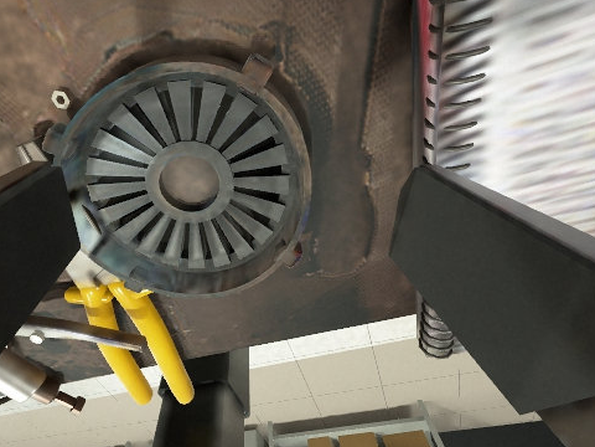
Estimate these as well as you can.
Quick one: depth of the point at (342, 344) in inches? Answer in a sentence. The distance between the lens and the point at (342, 344) is 72.3 in.
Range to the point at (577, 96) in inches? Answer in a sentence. The depth at the point at (577, 96) is 4.7 in.
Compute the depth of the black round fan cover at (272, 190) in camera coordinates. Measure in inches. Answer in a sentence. In camera coordinates, the black round fan cover at (272, 190) has a depth of 5.5 in.
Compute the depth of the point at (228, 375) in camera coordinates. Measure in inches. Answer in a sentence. The point at (228, 375) appears at a camera distance of 21.1 in.
